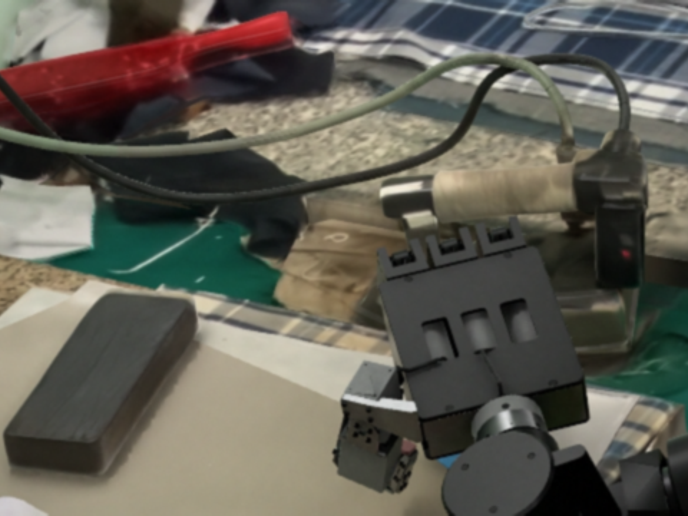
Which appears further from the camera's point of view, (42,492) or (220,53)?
(220,53)

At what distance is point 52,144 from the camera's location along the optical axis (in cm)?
262.0

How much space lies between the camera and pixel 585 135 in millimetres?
2807

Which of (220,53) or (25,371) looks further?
(220,53)

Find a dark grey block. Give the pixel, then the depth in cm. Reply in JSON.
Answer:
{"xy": [106, 340], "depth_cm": 256.6}

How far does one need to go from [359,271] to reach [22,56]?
43.1 cm

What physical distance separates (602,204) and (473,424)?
0.356 m

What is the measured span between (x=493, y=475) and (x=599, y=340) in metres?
0.542

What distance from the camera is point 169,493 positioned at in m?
2.449

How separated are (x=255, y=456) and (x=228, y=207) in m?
0.374

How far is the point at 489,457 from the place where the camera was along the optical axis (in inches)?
81.20

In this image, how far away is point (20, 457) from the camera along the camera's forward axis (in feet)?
8.152

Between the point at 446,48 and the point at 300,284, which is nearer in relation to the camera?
the point at 300,284

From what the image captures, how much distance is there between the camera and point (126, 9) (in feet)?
9.682

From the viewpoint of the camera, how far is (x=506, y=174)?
256.8 centimetres

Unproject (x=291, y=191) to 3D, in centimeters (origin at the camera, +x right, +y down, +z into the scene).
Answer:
(-3.9, -5.0, 271.5)

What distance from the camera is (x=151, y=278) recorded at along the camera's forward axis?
108.19 inches

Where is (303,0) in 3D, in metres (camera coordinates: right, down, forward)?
(-0.034, -0.217, 3.043)
